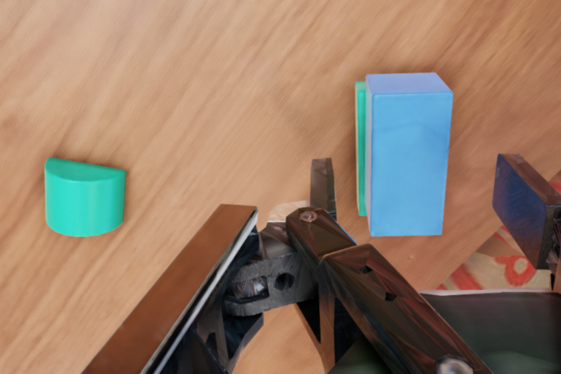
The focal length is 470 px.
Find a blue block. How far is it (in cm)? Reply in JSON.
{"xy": [413, 202], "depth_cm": 18.3}
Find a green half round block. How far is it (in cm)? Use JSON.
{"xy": [74, 213], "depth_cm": 21.4}
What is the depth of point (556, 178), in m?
0.248
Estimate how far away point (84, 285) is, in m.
0.251
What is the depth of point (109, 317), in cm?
25.9
